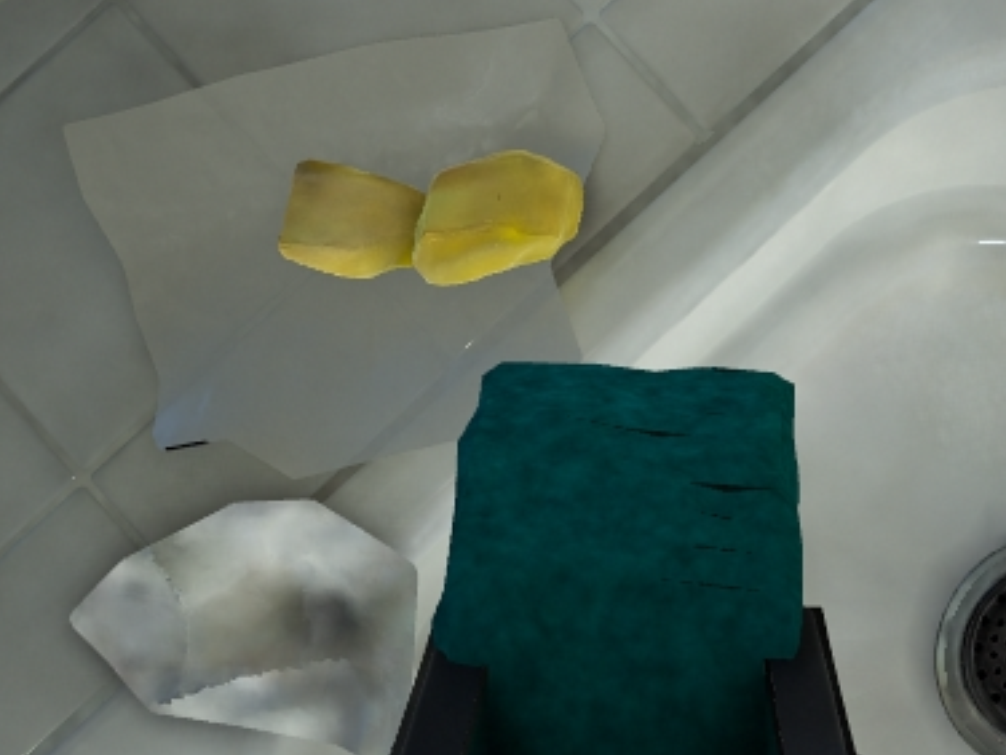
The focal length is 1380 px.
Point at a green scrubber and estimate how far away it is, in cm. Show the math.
Location: (662, 590)
Endpoints: (442, 595), (801, 595)
Span in the image = 801 - 442 = 359 px
Real span ≈ 3.7 cm
Depth = focal length * real span / span in the image = 1380 * 3.7 / 359 = 14.2 cm
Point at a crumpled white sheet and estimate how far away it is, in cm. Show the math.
Location: (191, 627)
Endpoints: (104, 576), (414, 648)
Span in the image = sqrt((414 - 104)^2 + (648 - 576)^2) = 318 px
Real span ≈ 10.0 cm
Depth = focal length * real span / span in the image = 1380 * 10.0 / 318 = 43.4 cm
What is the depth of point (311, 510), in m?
0.43
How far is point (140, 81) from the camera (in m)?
0.46
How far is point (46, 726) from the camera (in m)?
0.45
